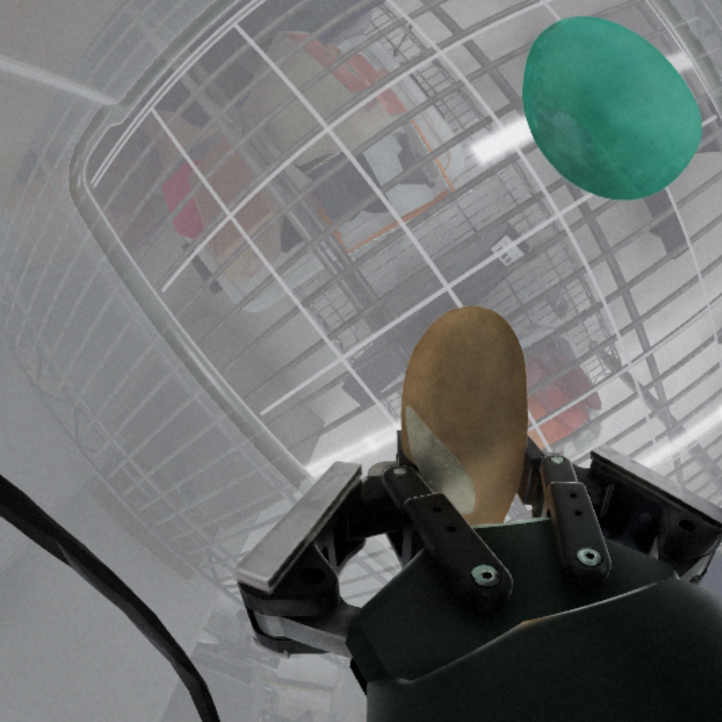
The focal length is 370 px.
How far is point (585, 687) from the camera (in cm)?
2.5
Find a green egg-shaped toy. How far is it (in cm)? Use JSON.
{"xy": [605, 110], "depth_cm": 7.2}
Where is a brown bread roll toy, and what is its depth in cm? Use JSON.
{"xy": [456, 358], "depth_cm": 12.2}
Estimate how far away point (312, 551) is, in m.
0.082
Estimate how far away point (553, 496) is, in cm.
9.5
